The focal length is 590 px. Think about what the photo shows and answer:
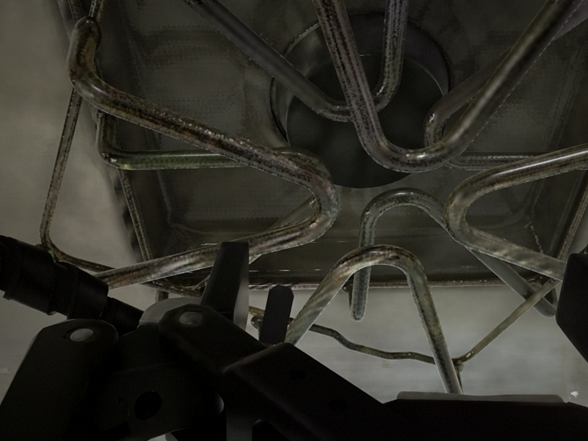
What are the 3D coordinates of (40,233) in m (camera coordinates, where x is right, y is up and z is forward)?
(-0.102, -0.005, 0.240)

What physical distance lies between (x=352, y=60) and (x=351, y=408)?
0.325 ft

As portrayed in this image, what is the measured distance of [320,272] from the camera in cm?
31.5

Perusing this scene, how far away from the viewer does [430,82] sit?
0.735 ft

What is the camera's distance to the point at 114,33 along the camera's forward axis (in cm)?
23.8

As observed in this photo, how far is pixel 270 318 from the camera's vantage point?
14.4 cm

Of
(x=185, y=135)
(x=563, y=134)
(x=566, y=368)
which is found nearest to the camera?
(x=185, y=135)

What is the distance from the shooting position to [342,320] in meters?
0.341

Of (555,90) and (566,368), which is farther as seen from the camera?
(566,368)

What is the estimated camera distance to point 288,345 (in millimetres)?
96

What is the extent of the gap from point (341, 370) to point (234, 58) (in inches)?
7.88

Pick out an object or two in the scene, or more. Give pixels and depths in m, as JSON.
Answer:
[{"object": "burner grate", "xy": [338, 272], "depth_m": 0.211}]

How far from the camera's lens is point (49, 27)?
220 mm

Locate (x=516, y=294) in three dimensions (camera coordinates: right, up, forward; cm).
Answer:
(12.5, -4.1, 32.6)

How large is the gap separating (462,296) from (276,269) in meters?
0.106

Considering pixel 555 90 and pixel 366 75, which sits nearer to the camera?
pixel 366 75

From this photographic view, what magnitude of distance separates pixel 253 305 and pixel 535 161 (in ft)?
0.631

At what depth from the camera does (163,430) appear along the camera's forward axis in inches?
4.39
